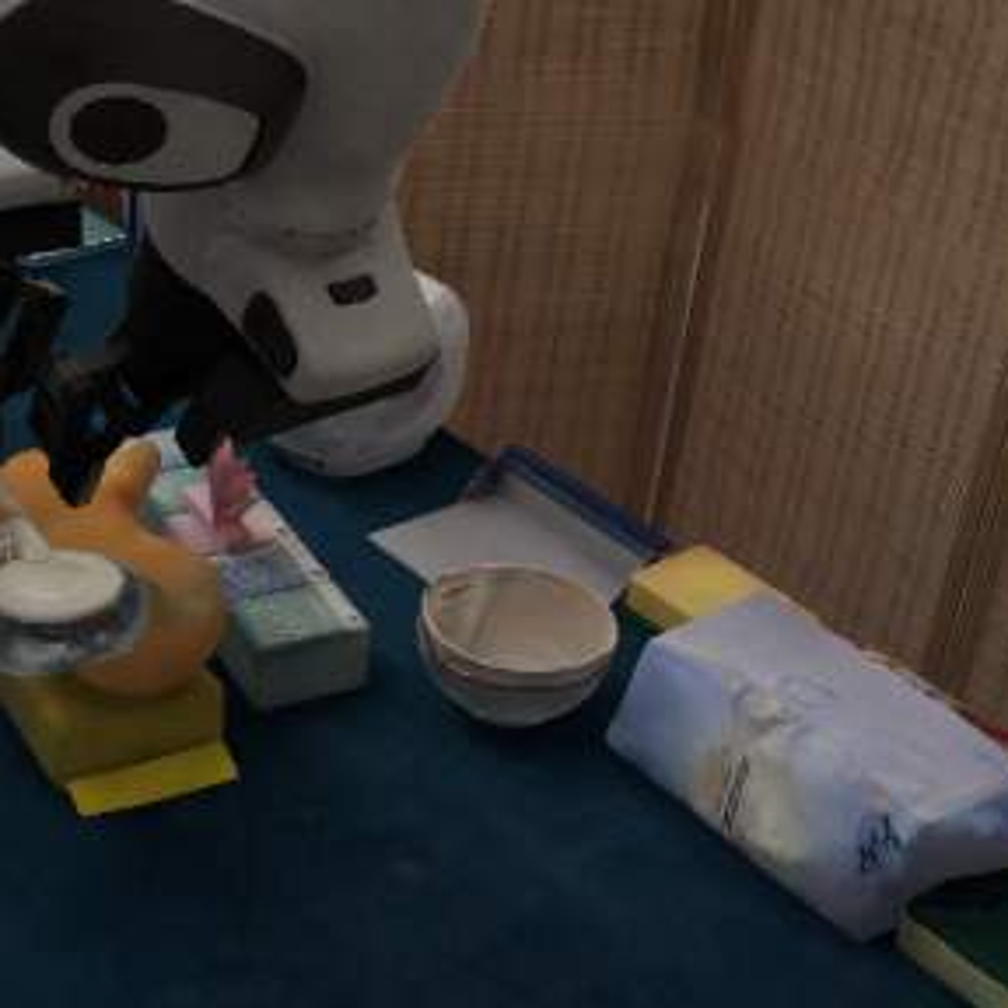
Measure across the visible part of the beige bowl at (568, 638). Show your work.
True size ≈ 11.3 cm
Endpoints: (427, 624), (615, 624)
Size in pixels = 615 - 427 = 188 px
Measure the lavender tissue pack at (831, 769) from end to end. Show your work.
True size ≈ 21.6 cm
Endpoints: (654, 637), (970, 874)
Size in pixels = √((970 - 654)² + (874 - 637)²) = 395 px
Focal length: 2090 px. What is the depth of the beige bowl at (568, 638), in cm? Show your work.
Depth = focal length × true size / size in pixels = 2090 × 11.3 / 188 = 125.6 cm
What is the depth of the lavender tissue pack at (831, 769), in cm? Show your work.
Depth = focal length × true size / size in pixels = 2090 × 21.6 / 395 = 114.3 cm
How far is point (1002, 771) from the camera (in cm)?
111.1
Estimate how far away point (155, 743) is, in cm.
120.5
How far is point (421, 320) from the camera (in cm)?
79.0
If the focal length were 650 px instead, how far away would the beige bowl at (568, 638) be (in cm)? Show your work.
Depth = focal length × true size / size in pixels = 650 × 11.3 / 188 = 39.1 cm
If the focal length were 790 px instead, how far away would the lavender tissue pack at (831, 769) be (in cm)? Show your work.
Depth = focal length × true size / size in pixels = 790 × 21.6 / 395 = 43.2 cm
